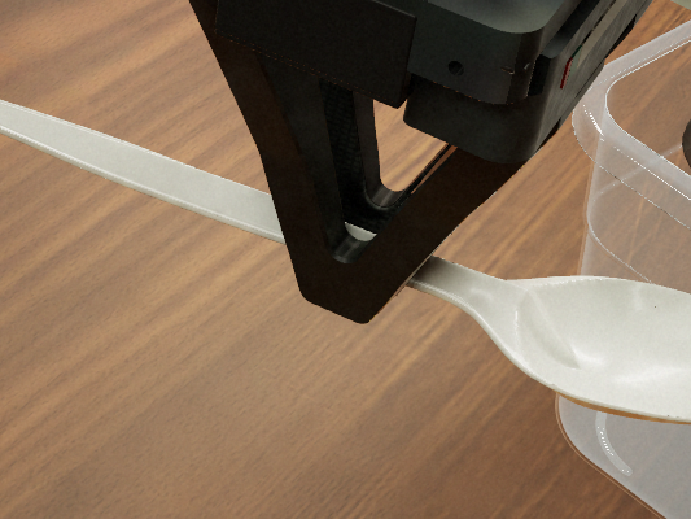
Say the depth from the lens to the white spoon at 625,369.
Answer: 0.478 m
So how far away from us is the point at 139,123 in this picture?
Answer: 0.743 m
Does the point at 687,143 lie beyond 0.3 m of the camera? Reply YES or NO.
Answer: YES
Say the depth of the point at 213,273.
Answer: 0.699 m
